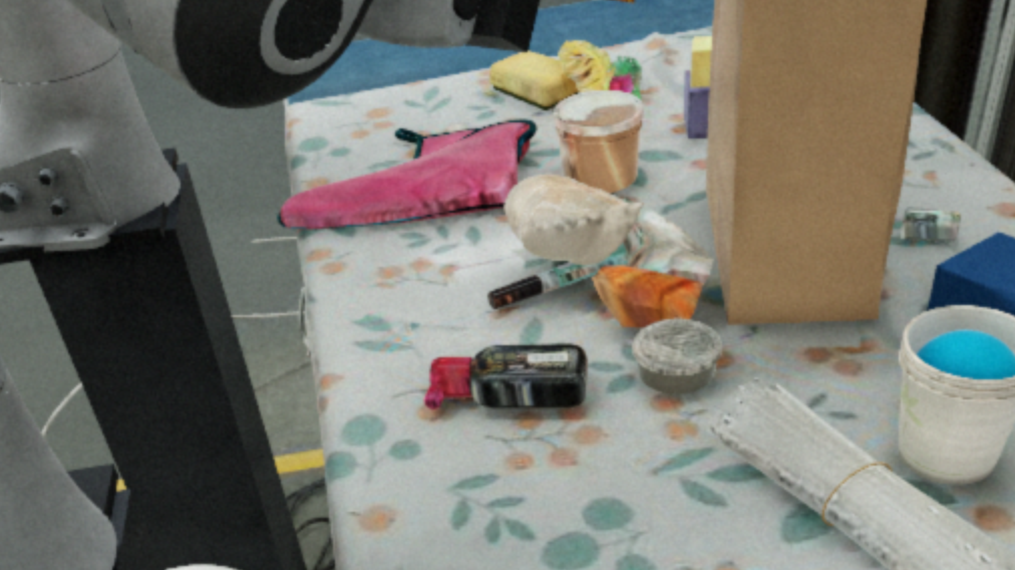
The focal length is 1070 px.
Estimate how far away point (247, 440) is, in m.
1.203
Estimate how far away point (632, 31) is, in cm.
123.8
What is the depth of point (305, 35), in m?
0.411
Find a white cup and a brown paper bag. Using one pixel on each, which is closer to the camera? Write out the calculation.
White cup: pixel (957, 442), depth ≈ 61.3 cm
Brown paper bag: pixel (779, 179), depth ≈ 71.3 cm
Compare the depths: 61.3 < 71.3
Closer: white cup
